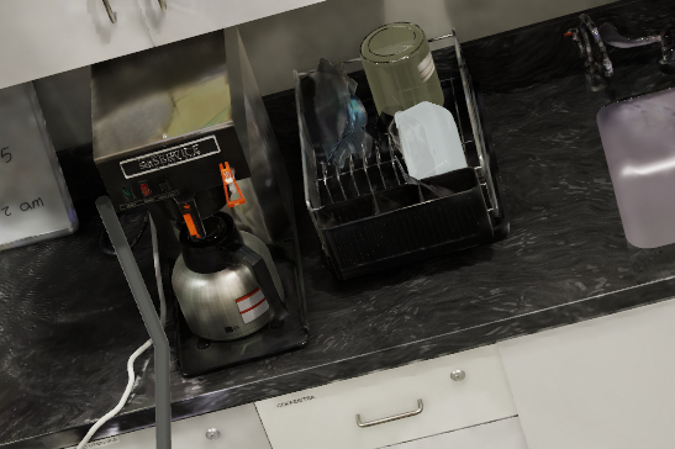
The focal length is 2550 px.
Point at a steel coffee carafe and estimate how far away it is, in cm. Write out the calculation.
Position in the image: (232, 280)
Endpoints: (175, 293), (271, 258)
Apparent size = √((271 - 175)² + (293 - 258)²) = 102 px
Real size ≈ 16.2 cm
Depth = focal length · real size / apparent size = 2550 · 16.2 / 102 = 405.0 cm
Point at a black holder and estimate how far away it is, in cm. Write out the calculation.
Position in the image: (426, 216)
Endpoints: (325, 245), (484, 202)
Apparent size = √((484 - 325)² + (245 - 202)²) = 165 px
Real size ≈ 25.5 cm
Depth = focal length · real size / apparent size = 2550 · 25.5 / 165 = 394.1 cm
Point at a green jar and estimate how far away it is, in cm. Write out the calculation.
Position in the image: (391, 69)
Endpoints: (367, 79), (433, 60)
Apparent size = √((433 - 367)² + (79 - 60)²) = 69 px
Real size ≈ 11.0 cm
Depth = focal length · real size / apparent size = 2550 · 11.0 / 69 = 406.5 cm
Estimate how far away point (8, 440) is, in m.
4.064
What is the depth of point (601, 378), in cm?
402.1
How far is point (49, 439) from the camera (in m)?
4.059
